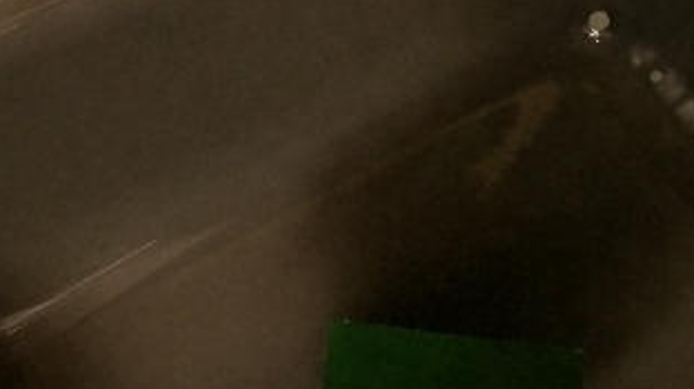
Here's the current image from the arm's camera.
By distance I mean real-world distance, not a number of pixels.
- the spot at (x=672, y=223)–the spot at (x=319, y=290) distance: 0.088 metres
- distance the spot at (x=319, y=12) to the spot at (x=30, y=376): 0.102 metres
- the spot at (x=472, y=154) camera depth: 0.146 metres
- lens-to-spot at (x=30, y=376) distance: 0.136 metres
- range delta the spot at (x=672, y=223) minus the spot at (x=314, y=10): 0.028 metres
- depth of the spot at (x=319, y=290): 0.138 metres
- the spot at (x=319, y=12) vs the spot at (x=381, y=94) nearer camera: the spot at (x=319, y=12)
